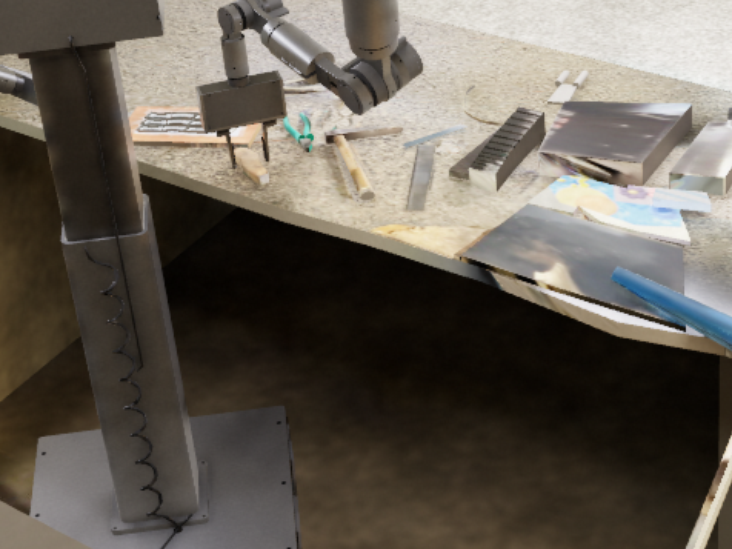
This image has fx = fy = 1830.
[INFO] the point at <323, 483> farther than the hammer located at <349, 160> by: 0.64 meters.
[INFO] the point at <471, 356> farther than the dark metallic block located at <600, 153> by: 1.17 meters.
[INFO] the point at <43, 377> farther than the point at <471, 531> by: 0.68 meters.
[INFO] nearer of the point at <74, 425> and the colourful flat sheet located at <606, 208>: The colourful flat sheet located at <606, 208>.
